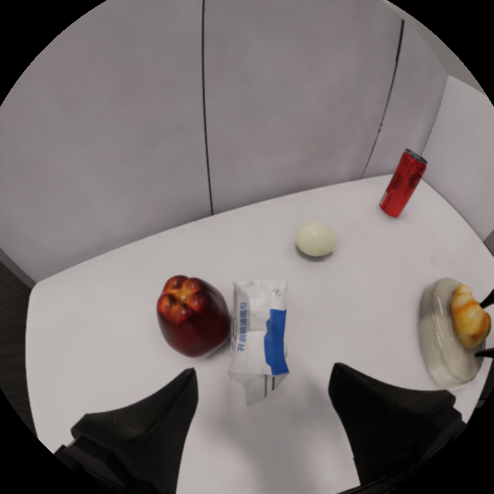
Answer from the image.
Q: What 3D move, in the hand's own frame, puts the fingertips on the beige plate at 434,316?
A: Right by 25.5 cm, down by 2.2 cm, forward by 8.4 cm
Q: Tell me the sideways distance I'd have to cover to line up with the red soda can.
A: Right by 28.7 cm
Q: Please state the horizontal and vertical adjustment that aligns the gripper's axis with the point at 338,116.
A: Right by 15.2 cm, up by 31.0 cm
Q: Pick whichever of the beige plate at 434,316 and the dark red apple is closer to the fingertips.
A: The dark red apple
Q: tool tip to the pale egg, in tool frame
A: Right by 7.8 cm, up by 8.8 cm, forward by 14.9 cm
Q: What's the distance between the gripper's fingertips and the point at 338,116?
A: 38.6 cm
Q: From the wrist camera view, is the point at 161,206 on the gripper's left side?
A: Yes
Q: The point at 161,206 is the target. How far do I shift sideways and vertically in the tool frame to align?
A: Left by 13.6 cm, up by 13.8 cm
